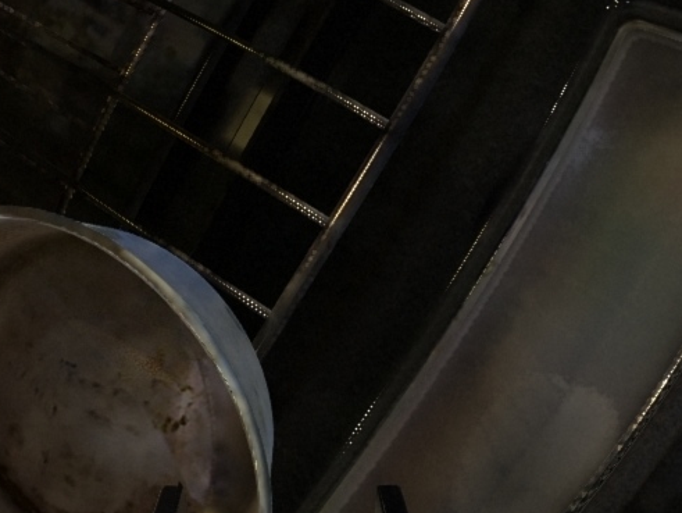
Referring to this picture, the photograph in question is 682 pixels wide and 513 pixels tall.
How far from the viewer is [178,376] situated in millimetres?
206

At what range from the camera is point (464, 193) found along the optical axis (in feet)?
1.07

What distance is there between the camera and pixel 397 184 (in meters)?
0.36

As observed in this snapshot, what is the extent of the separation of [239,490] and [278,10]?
0.38 metres

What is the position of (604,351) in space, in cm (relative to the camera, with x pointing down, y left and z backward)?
(4.6, -12.9, -26.7)

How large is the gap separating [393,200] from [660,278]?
6.46 inches

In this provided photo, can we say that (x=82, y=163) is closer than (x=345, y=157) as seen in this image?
Yes

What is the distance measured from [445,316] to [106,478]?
7.63 inches

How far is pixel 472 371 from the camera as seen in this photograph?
312mm

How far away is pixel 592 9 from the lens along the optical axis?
297 millimetres

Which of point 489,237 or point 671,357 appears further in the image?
point 489,237

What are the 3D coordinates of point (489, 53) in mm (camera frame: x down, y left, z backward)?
(-122, -92, -339)

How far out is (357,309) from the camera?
0.35m

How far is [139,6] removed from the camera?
1.004 ft

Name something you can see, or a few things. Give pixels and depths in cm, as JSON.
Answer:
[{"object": "oven rack", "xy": [147, 38], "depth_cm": 30.3}]

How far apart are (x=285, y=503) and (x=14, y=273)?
8.72 inches

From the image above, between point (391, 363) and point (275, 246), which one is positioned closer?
point (391, 363)

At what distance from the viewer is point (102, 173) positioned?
18.93 inches
